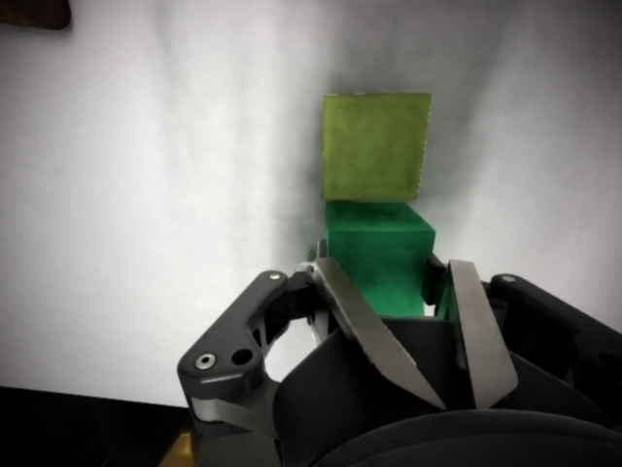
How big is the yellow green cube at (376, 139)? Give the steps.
True span ≈ 5.4 cm
Endpoints: (376, 93), (376, 200)
Span in the image = 200 - 93 = 107 px
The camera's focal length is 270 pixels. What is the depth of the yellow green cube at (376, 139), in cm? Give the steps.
Distance from the camera = focal length * true span / span in the image = 270 * 5.4 / 107 = 13.6 cm
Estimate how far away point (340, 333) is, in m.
0.089
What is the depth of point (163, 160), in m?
0.205
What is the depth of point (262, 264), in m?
0.234
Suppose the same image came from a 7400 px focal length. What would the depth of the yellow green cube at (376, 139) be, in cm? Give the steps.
Distance from the camera = focal length * true span / span in the image = 7400 * 5.4 / 107 = 373.5 cm
